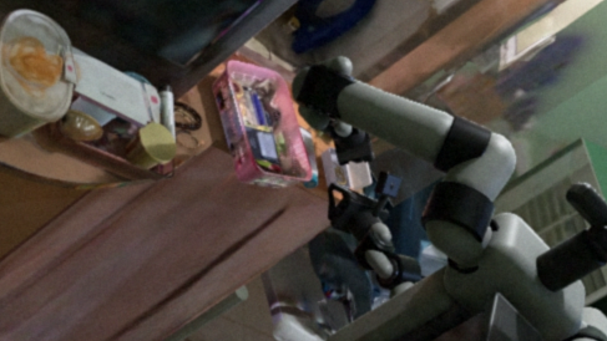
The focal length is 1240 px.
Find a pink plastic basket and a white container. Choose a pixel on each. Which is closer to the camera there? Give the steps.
Pink plastic basket: pixel (271, 110), depth ~ 232.8 cm
White container: pixel (6, 103), depth ~ 176.7 cm
Depths: 176.7 < 232.8
Answer: white container
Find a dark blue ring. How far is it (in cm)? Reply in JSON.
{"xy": [335, 24], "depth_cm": 254.0}
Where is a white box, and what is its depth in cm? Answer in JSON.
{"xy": [121, 92], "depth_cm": 194.3}
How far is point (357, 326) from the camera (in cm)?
195.7
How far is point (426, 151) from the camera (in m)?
1.84
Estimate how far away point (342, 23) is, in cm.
253.4
